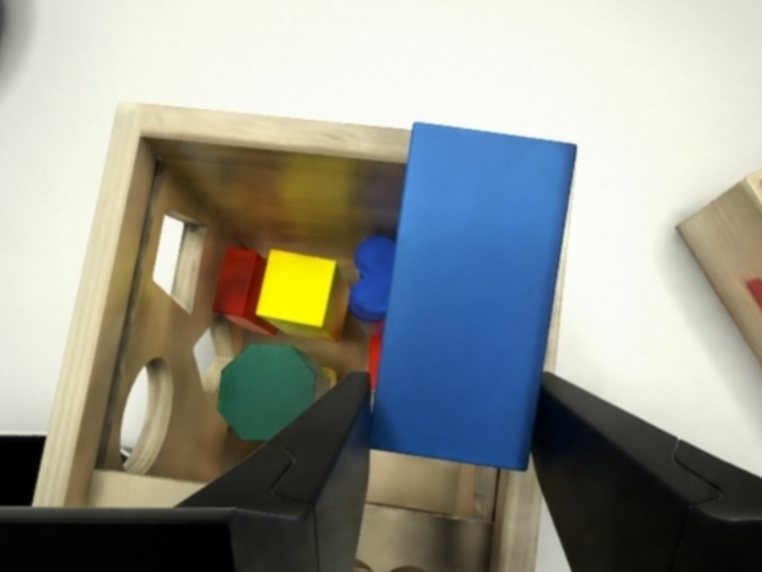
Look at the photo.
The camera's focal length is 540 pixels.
lateral delta fingertips to the wooden box located at column 758, row 287
(in cm) Tell me briefly.

Maybe 16.5 centimeters to the right.

11 centimeters forward along the gripper axis — would that still leave it short of the wooden box located at column 758, row 287?

Yes.

